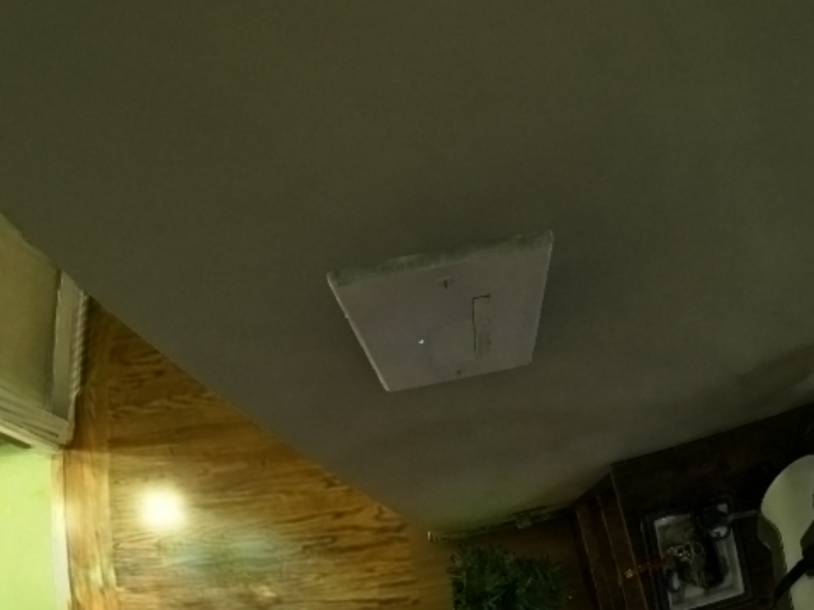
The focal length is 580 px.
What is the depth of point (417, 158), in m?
0.155
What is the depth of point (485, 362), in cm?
29.2
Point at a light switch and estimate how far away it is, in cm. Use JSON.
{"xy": [427, 288], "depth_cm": 21.0}
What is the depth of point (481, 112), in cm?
14.4
